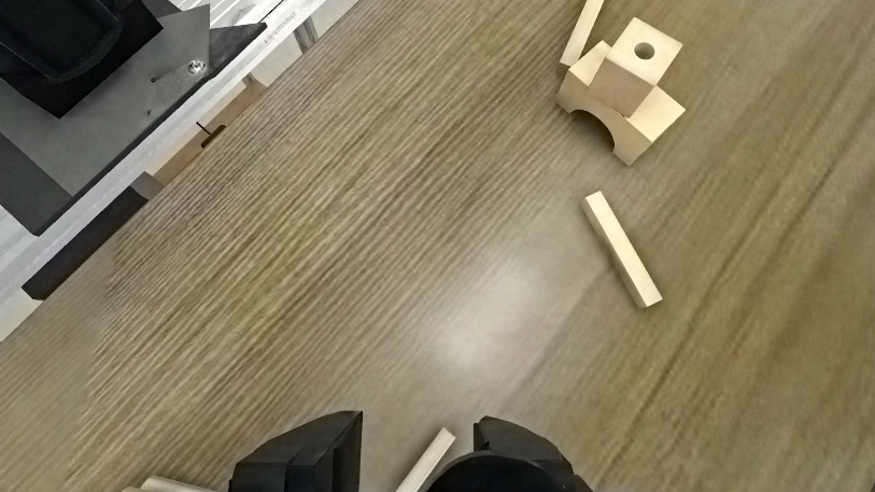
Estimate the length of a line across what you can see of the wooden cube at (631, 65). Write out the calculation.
Actual size ≈ 2.8 cm
Edges: (609, 51), (657, 83)
Apparent size = √((657 − 609)² + (83 − 51)²) = 58 px
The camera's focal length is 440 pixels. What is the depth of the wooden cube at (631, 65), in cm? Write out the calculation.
Distance = focal length × actual size / apparent size = 440 × 2.8 / 58 = 21.2 cm
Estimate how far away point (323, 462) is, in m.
0.090
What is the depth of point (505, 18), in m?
0.292
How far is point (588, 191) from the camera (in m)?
0.262
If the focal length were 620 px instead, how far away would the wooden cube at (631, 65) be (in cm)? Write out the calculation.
Distance = focal length × actual size / apparent size = 620 × 2.8 / 58 = 29.9 cm
